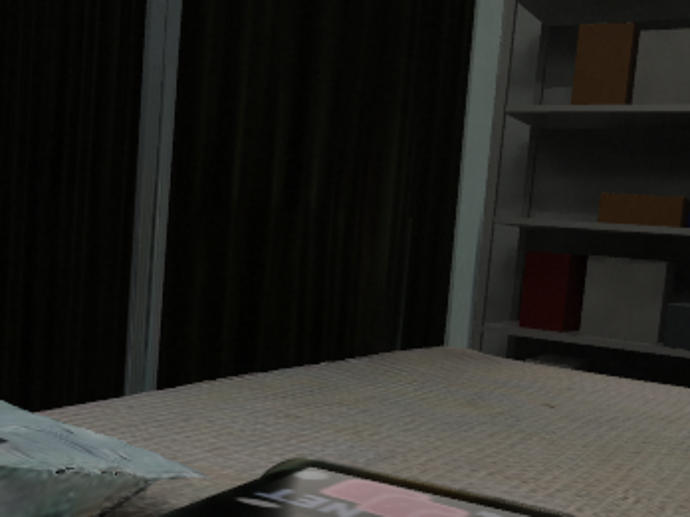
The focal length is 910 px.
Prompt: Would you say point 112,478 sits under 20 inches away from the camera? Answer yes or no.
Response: yes

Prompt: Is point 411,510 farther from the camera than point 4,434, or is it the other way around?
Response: Farther: point 4,434

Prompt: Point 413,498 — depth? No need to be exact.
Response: Around 8 inches.

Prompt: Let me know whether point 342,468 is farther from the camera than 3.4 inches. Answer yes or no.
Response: yes

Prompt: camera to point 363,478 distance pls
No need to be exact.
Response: Depth: 8 inches.

